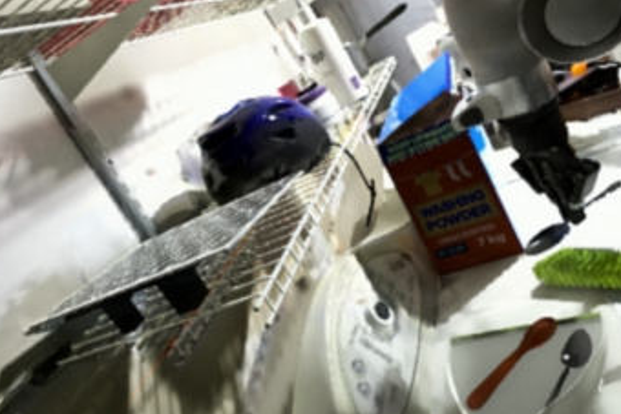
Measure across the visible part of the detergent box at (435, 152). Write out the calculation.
Real size ≈ 38.8 cm
Opposite edges: (406, 85), (485, 264)
Size in the image = √((485 − 406)² + (264 − 85)²) = 196 px
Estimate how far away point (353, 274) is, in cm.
68.9
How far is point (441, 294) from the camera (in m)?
0.777
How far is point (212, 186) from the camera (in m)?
0.726
